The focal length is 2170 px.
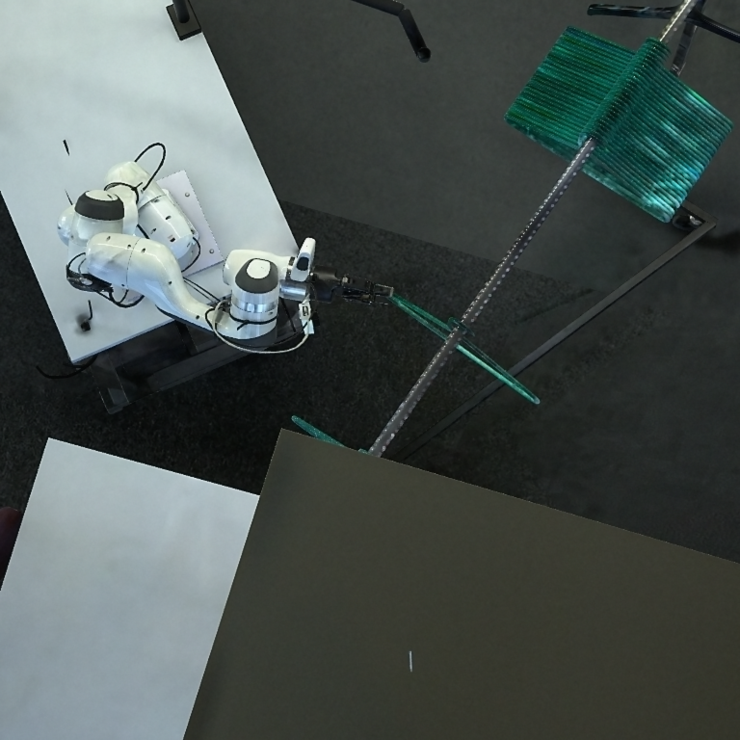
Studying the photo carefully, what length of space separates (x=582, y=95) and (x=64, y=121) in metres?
1.41

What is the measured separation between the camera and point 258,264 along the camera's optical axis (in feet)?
14.54

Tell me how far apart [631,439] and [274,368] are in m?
0.99

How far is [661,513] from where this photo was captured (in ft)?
19.13

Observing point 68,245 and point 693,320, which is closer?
point 68,245

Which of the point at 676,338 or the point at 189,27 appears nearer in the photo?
the point at 189,27

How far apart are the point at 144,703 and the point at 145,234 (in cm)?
109.2

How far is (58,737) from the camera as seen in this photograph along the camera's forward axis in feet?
16.45

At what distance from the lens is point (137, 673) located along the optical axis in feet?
16.54

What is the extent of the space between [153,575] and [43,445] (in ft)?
3.10

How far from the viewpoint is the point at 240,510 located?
511.4 centimetres

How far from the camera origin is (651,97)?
451.7 centimetres

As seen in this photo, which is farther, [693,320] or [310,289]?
[693,320]

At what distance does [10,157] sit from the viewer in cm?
528.2

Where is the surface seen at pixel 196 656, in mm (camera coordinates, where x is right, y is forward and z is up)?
(-404, 5046, -665)

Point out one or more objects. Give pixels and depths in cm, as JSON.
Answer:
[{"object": "silver clothes rail", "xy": [703, 224], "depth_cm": 583.5}, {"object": "green hanger", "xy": [528, 393], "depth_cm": 444.3}]

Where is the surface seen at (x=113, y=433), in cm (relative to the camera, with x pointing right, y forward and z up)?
(-69.8, 590.9, -17.2)

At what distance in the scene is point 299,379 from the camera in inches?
233.39
